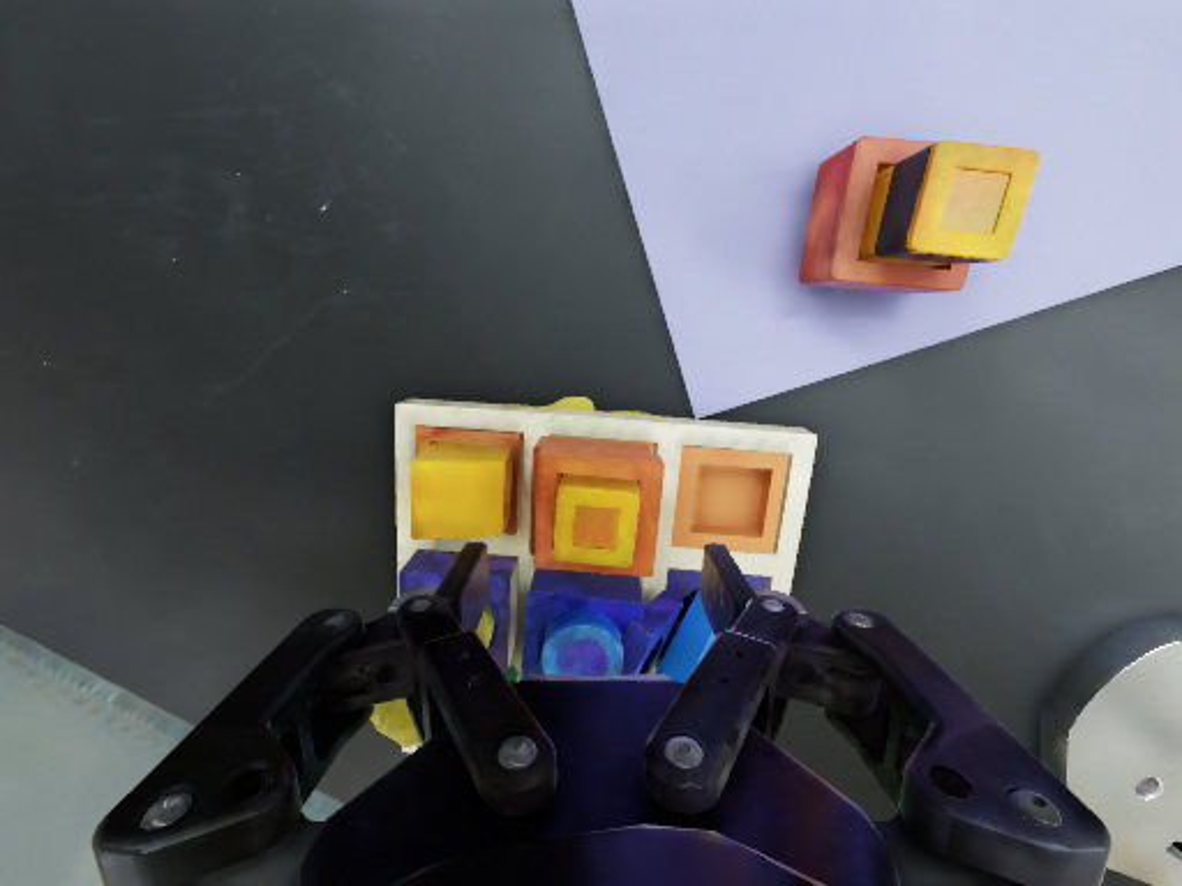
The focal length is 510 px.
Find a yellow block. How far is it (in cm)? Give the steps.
Location: (472, 494)
Endpoints: (410, 490), (510, 490)
Span in the image = 510 - 410 = 100 px
Physical span ~ 4.5 cm
Distance from the camera = focal length * physical span / span in the image = 510 * 4.5 / 100 = 22.9 cm
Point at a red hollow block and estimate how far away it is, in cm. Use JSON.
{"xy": [832, 238], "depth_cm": 21.2}
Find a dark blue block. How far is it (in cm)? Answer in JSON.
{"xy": [633, 642], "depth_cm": 23.3}
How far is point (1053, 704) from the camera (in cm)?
29.4
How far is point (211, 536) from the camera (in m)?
0.29
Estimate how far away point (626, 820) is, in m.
0.07
